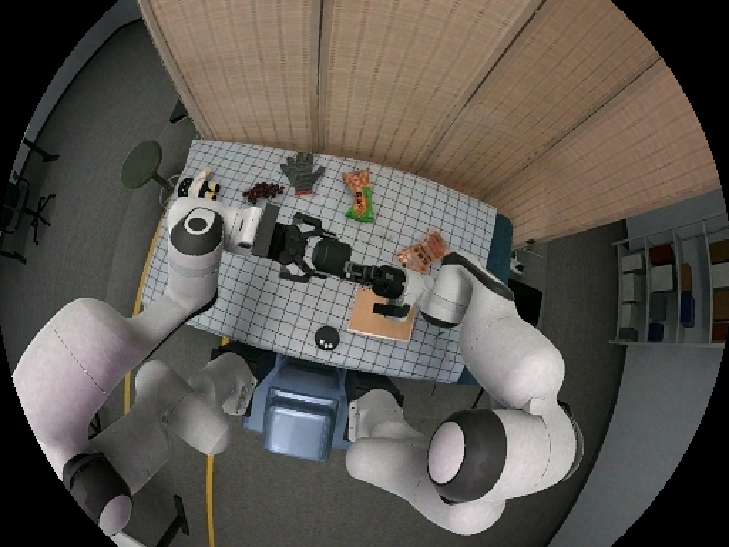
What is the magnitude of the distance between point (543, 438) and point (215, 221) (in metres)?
0.513

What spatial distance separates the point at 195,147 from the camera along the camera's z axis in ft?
2.621

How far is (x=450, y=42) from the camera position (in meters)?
0.423

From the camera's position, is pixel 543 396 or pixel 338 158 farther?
pixel 338 158

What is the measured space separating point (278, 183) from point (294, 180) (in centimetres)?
6.0

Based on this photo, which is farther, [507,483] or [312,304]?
[312,304]

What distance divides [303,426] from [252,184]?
85.5 cm

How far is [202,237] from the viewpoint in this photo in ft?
1.038

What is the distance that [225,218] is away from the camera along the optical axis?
1.290 feet

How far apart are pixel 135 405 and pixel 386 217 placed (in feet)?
2.894

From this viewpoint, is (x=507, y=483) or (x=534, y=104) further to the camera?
(x=534, y=104)

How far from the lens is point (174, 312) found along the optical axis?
328 mm

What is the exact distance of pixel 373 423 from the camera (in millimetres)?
588

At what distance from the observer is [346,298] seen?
0.815m

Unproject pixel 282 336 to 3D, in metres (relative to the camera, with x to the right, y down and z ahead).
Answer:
(-0.264, 0.204, 0.770)

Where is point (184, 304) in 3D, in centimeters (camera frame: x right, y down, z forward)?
(-30.4, 5.2, 35.1)

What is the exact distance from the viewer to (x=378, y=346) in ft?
2.655
